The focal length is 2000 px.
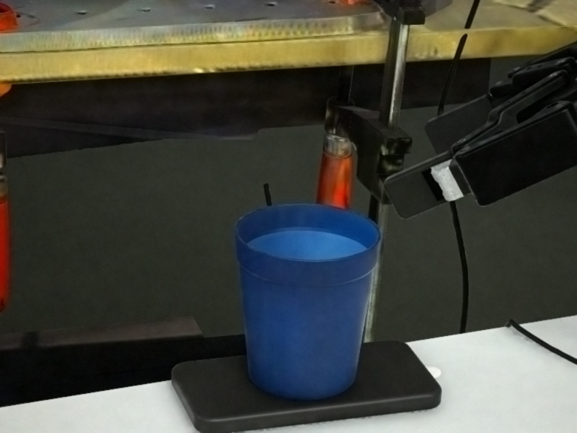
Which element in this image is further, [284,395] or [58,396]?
[58,396]

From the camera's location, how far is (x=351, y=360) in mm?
1047

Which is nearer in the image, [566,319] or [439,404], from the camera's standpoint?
[439,404]

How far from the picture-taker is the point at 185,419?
104.4 centimetres

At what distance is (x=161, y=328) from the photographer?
90.25 inches

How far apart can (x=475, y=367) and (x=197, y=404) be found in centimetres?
16.9

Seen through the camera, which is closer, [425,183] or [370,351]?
[425,183]

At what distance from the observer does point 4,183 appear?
1225 mm

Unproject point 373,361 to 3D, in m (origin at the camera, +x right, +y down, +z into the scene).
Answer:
(0.046, 0.079, 1.086)

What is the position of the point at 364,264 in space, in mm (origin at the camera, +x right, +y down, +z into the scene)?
(38, 25, 1017)

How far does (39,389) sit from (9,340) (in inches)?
4.12

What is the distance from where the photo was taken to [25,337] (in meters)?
2.256

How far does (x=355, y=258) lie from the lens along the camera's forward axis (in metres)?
1.010

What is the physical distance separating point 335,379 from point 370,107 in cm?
33.1

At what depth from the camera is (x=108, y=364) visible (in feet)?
7.223

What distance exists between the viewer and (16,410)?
104.6cm

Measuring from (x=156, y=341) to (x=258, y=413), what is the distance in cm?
123.9
